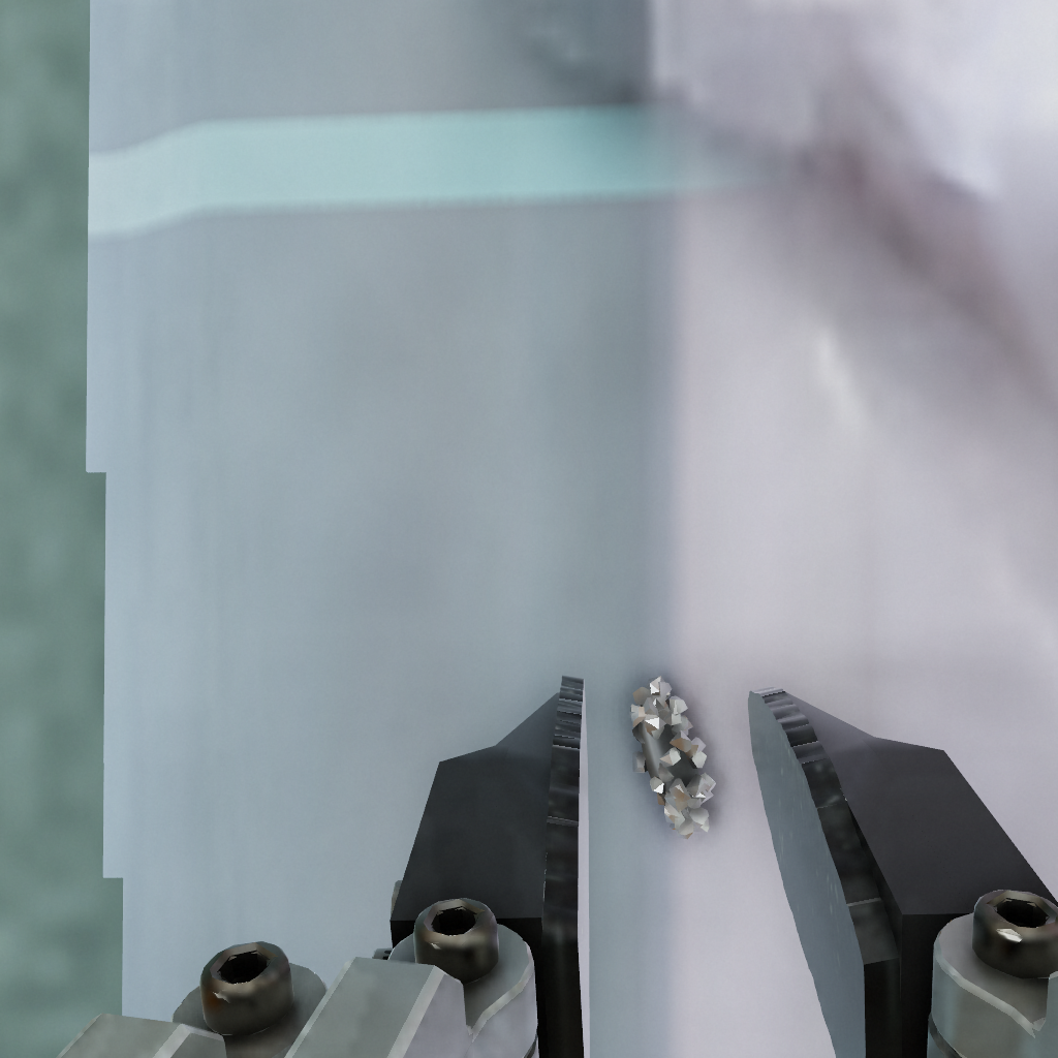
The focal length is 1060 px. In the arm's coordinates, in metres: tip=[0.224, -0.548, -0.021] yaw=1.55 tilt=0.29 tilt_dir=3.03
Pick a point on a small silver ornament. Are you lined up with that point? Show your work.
Small silver ornament: at (674, 743)
Going straight down, the gripper lands at: (649, 689)
Error right in the image ~ 0.004 m
Error up in the image ~ -0.008 m
Image right, in the arm's axes = (cos(yaw), sin(yaw)) = (cos(1.55), sin(1.55)) = (0.021, 1.000)
Image up, in the arm's axes = (-sin(yaw), cos(yaw)) = (-1.000, 0.021)
Move = error right * image right + error up * image up = 0.004 * (0.021, 1.000) + (-0.008) * (-1.000, 0.021) = (0.008, 0.004) m
Target = tip + move = (0.224, -0.548) + (0.008, 0.004) = (0.232, -0.544) m
Distance to move = sqrt(0.008**2 + 0.004**2) = 0.009 m
Lined up (within 0.02 m)? 0.009 < 0.02, so yes
